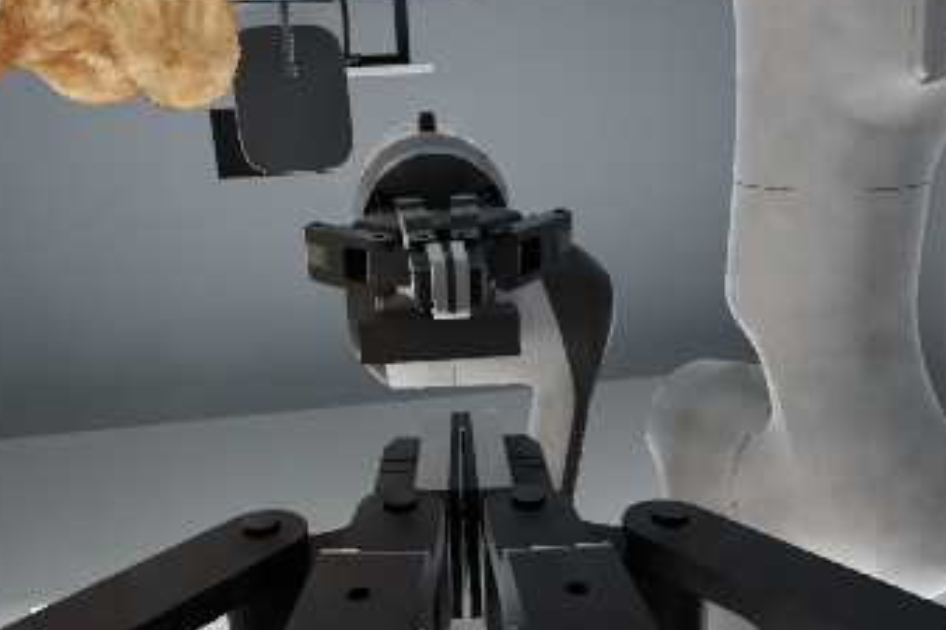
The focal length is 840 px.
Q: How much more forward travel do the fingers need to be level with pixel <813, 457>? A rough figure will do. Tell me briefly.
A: Something like 0.32 m.
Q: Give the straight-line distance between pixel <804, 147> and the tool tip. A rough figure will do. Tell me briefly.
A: Roughly 0.40 m.
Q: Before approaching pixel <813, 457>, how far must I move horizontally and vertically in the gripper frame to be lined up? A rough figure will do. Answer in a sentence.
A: It's 0.21 m right and 0.13 m down in the gripper's frame.
